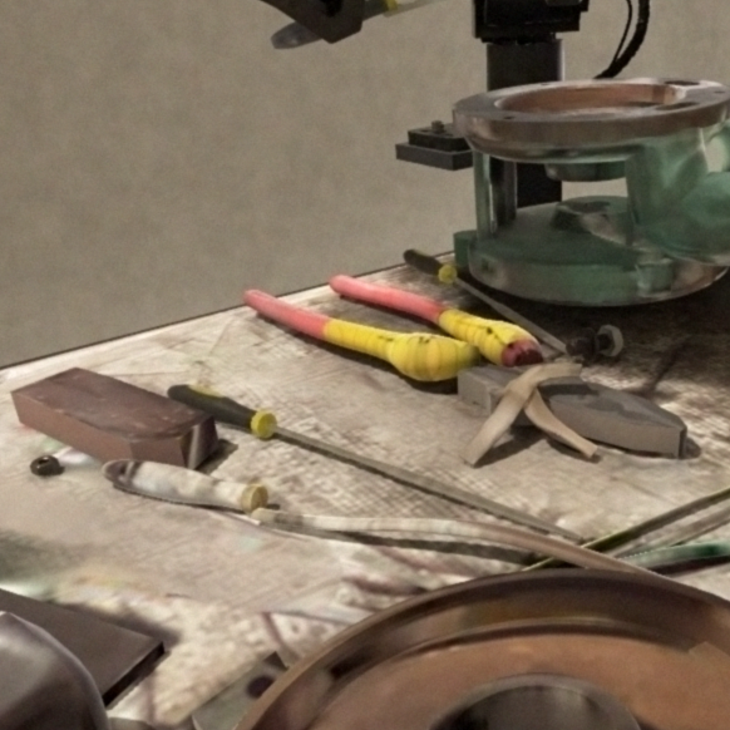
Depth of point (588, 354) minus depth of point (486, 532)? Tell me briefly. 10.4 cm, approximately.
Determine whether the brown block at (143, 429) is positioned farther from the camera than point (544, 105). Nope
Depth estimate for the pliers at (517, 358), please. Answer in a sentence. It's roughly 29.1 cm from the lens.
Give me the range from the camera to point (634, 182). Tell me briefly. 34.4 cm, roughly.
